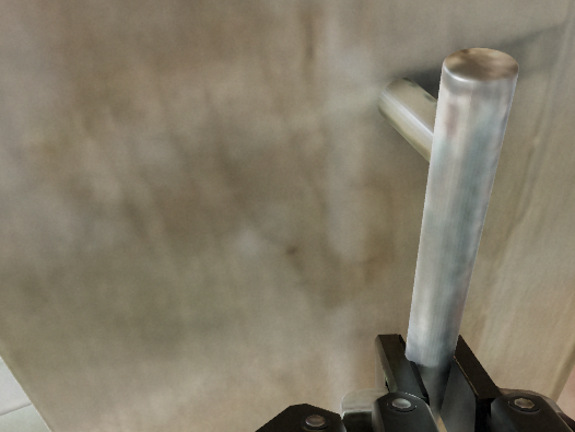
<question>Determine whether the spot at (218, 390) or the spot at (31, 399) is closer to the camera.</question>
<answer>The nearer to the camera, of the spot at (218, 390) and the spot at (31, 399), is the spot at (31, 399).</answer>
<question>Seen from the camera, which is farther off, the spot at (561, 74) or the spot at (432, 116)?</question>
<answer>In this photo, of the spot at (561, 74) and the spot at (432, 116), the more distant one is the spot at (561, 74).</answer>
<question>Please give distance of the spot at (31, 399) from the spot at (285, 138).</question>
<answer>The straight-line distance between the spot at (31, 399) and the spot at (285, 138) is 8.9cm.</answer>
<question>How much is the distance from the spot at (218, 390) to the spot at (496, 60)?</question>
<answer>In the real scene, the spot at (218, 390) and the spot at (496, 60) are separated by 11.7cm, point to point.</answer>
<question>depth from camera for the spot at (307, 163)</question>
<answer>Along the camera's viewing axis, the spot at (307, 163) is 12.3cm out.</answer>
<question>i need the depth for the spot at (285, 138)</question>
<answer>The distance from the camera to the spot at (285, 138) is 11.7cm.</answer>
<question>Distance of the spot at (496, 60) from the lens?</question>
<answer>In this image, the depth of the spot at (496, 60) is roughly 9.3cm.</answer>
